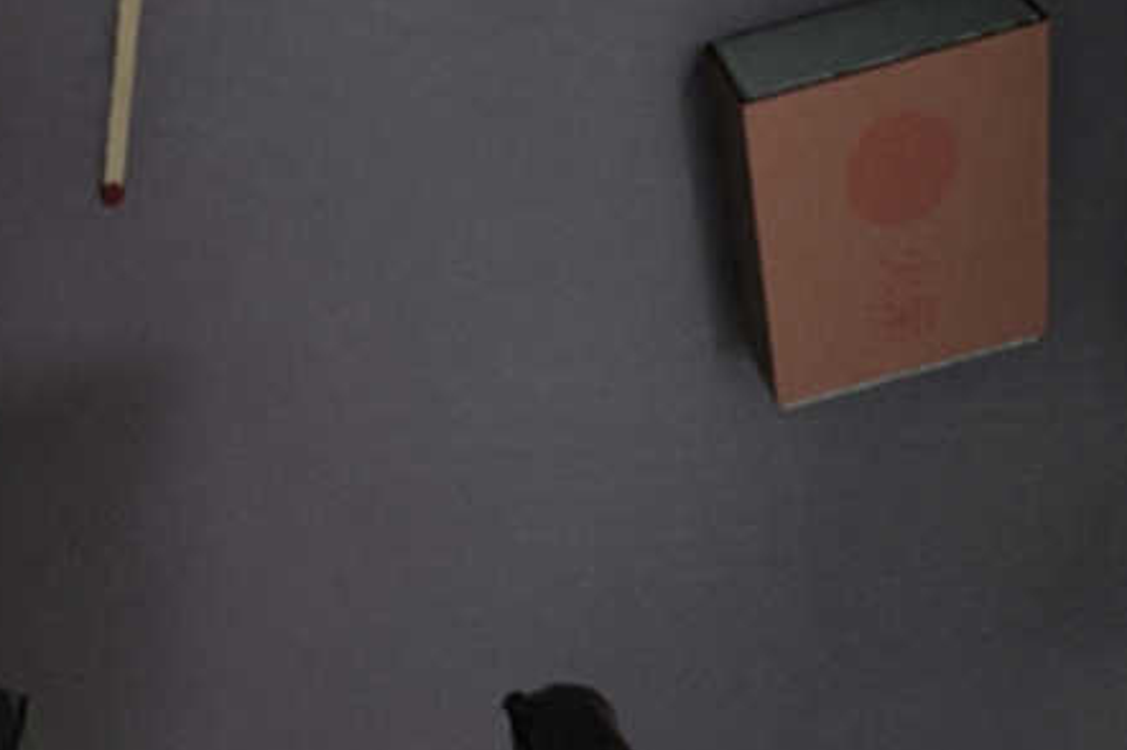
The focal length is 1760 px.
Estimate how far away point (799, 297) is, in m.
0.21
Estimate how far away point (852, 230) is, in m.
0.21
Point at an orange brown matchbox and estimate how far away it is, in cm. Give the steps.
Position in the image: (929, 202)
Edge pixels: (729, 229), (1047, 142)
Size in pixels = sqrt((1047 - 729)^2 + (229 - 142)^2) = 330 px
Actual size: about 3.8 cm
Distance = focal length * actual size / size in pixels = 1760 * 3.8 / 330 = 20.3 cm
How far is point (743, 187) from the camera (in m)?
0.21
